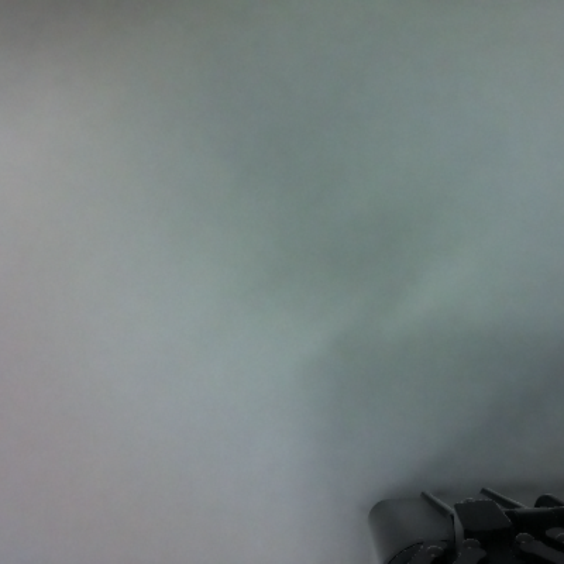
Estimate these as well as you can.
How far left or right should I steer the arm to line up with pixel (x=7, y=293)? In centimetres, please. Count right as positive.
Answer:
-19.4
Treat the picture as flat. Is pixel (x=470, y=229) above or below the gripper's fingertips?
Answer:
above
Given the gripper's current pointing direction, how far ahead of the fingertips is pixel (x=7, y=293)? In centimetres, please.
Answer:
10.5
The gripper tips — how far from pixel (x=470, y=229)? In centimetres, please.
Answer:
16.1
